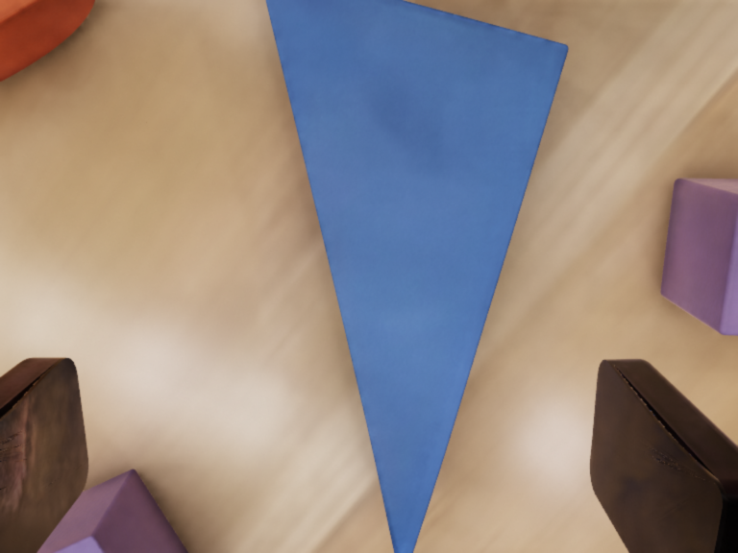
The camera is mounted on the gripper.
Judging by depth only, is the spot at [657, 495] nearer to the viewer than the blue triangular block at [437, 165]? Return a boolean.
true

The spot at [230, 56] to the blue triangular block at [437, 165], how far?
7.2 centimeters

The spot at [77, 0] from the spot at [90, 106], distance?
3.9 centimeters

